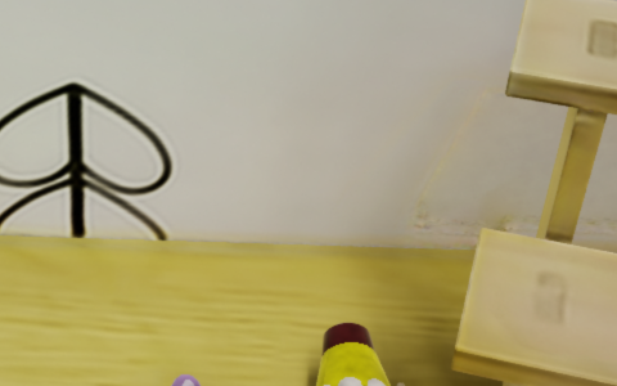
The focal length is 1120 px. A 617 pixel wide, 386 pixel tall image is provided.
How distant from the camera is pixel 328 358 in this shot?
1.447 feet

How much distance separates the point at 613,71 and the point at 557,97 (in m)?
0.019

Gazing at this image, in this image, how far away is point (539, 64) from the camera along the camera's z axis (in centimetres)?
35.9

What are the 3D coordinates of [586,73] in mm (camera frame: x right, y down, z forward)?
(86, -36, 356)

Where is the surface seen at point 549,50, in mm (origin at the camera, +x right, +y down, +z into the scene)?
(76, -45, 367)

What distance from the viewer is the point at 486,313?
352mm

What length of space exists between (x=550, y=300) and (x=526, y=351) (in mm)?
26

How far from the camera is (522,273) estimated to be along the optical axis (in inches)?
14.51

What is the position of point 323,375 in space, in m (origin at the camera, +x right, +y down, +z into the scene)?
(0.006, 0.071, 0.435)

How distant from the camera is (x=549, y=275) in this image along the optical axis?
1.209 ft

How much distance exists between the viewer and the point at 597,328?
1.148 ft

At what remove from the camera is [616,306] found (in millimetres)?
358

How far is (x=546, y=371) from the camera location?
335 mm

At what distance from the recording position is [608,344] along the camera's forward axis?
0.345m
